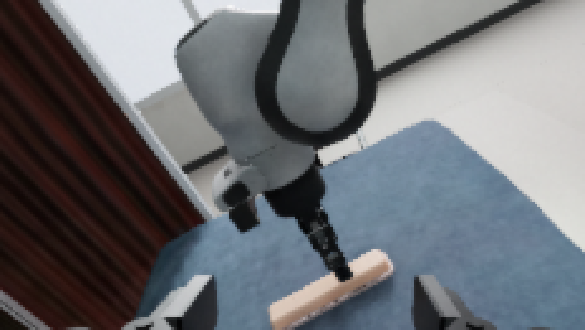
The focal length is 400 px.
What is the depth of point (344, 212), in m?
0.750
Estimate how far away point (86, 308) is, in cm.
98.4
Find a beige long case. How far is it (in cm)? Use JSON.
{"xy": [326, 298], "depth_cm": 57.2}
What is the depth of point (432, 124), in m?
0.870
